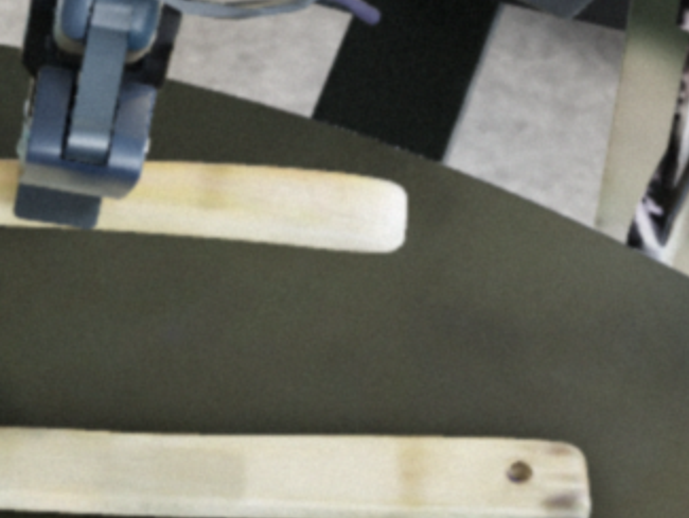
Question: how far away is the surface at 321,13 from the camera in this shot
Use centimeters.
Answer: Estimated at 210.5 cm.

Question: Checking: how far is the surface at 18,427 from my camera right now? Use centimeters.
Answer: The depth is 90.6 cm.

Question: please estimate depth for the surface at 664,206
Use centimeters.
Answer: Maybe 111.0 cm.

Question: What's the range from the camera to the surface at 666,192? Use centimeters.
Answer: It's 111.2 cm away.

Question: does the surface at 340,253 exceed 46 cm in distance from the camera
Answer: yep

